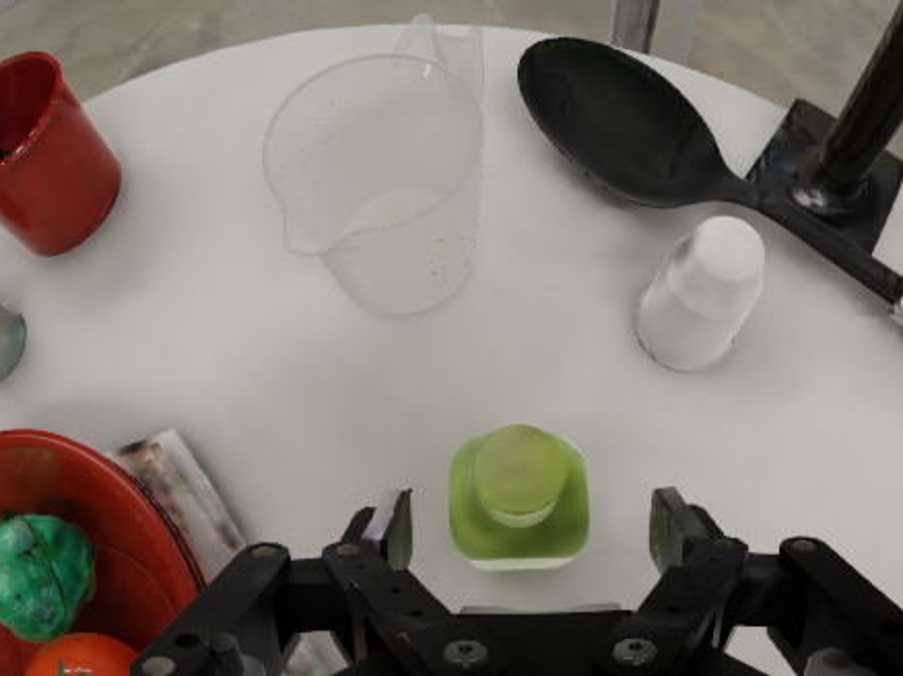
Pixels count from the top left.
In reality, the small container at (x=720, y=254) is 38 millimeters wide.
For the red mug at (x=77, y=184) versus the small container at (x=720, y=254), the deeper object is the red mug.
